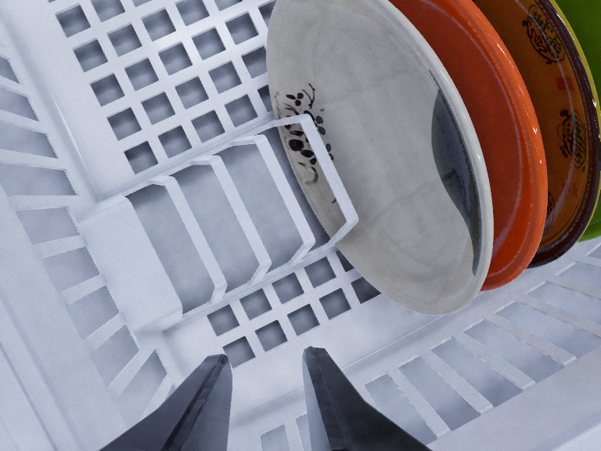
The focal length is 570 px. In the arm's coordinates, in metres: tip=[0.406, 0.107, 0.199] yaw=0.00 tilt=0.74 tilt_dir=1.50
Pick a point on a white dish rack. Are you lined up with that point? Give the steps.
White dish rack: at (52, 377)
Spot straight below the gripper: (254, 275)
Gap right in the picture ≈ -0.067 m
Gap up in the picture ≈ -0.018 m
Picture right, in the arm's axes = (cos(yaw), sin(yaw)) = (cos(0.00), sin(0.00)) = (1.000, 0.000)
Picture up, in the arm's axes = (-sin(yaw), cos(yaw)) = (0.000, 1.000)
Move = gap right × picture right + gap up × picture up = -0.067 × (1.000, 0.000) + (-0.018) × (0.000, 1.000) = (-0.067, -0.018) m
Target = tip + move = (0.406, 0.107) + (-0.067, -0.018) = (0.339, 0.089) m
Length of the move = √((-0.067)² + (-0.018)²) = 0.069 m
Lined up (within 0.02 m)? 0.069 ≥ 0.02, so no
